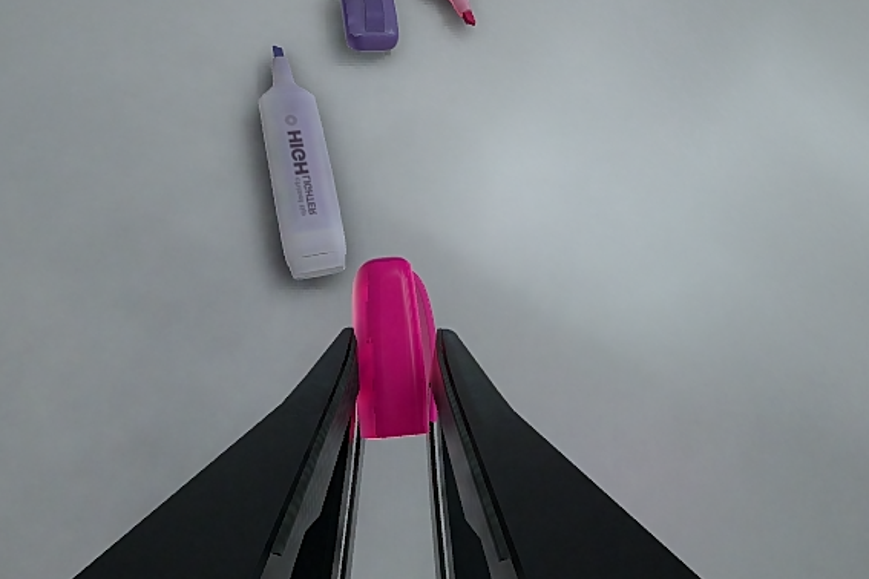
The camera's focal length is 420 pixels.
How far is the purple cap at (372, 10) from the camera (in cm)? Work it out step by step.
Actual size ≈ 2.7 cm
Endpoints: (342, 15), (395, 7)
Size in the image = sqrt((395 - 342)^2 + (15 - 7)^2) = 54 px
Distance = focal length * actual size / size in the image = 420 * 2.7 / 54 = 21.0 cm
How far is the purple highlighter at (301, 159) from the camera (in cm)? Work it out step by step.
Actual size ≈ 2.4 cm
Endpoints: (268, 166), (327, 155)
Size in the image = sqrt((327 - 268)^2 + (166 - 155)^2) = 60 px
Distance = focal length * actual size / size in the image = 420 * 2.4 / 60 = 16.8 cm
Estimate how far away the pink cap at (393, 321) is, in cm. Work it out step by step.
Actual size ≈ 3.6 cm
Endpoints: (391, 257), (398, 437)
Size in the image = sqrt((398 - 391)^2 + (437 - 257)^2) = 180 px
Distance = focal length * actual size / size in the image = 420 * 3.6 / 180 = 8.4 cm
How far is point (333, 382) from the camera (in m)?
0.07
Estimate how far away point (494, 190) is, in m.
0.20
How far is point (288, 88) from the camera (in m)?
0.18
